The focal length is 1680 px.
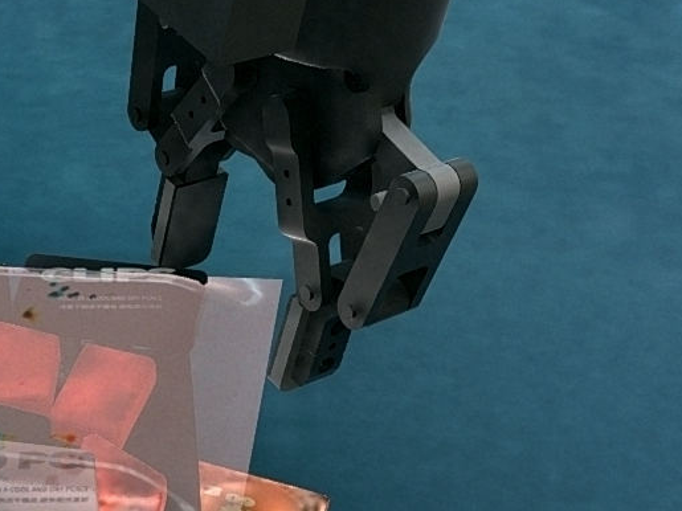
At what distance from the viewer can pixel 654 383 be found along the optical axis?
754 mm

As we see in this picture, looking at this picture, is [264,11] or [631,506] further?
[631,506]

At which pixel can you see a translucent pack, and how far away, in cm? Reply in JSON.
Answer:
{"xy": [162, 445], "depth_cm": 50.9}

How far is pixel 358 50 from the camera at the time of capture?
0.47m

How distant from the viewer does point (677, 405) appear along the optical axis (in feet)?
2.44

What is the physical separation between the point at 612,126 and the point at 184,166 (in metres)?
0.41

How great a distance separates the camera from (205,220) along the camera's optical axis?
577 mm

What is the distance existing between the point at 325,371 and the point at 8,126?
1.151 ft

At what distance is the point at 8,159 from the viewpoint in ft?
2.67

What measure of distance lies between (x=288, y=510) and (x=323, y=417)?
105 millimetres

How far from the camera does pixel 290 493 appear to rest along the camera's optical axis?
61.3cm

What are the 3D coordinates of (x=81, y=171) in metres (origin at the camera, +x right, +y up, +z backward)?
(-0.127, 0.041, -0.815)

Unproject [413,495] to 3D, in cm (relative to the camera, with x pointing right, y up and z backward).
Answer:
(2.9, -9.7, -68.1)

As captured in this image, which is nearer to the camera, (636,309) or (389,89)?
(389,89)

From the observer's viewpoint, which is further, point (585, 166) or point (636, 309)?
point (585, 166)

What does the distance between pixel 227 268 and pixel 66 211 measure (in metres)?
0.08

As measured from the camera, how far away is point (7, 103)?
2.788ft

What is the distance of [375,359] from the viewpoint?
74.0 centimetres
